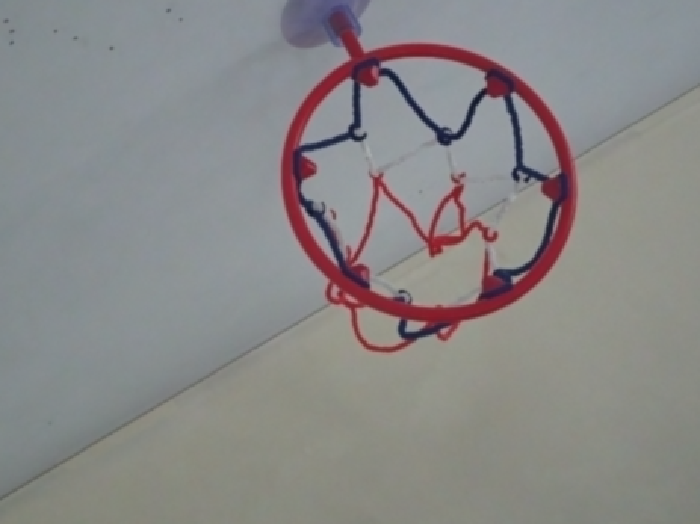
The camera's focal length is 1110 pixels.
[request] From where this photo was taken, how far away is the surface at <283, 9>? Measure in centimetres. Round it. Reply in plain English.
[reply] Estimated at 38 cm.
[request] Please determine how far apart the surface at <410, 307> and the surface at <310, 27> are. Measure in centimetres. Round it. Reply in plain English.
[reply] 11 cm or so.
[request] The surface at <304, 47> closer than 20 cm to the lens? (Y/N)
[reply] N
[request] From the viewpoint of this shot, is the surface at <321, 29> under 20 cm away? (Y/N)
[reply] N
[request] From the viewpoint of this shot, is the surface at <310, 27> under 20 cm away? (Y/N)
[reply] N
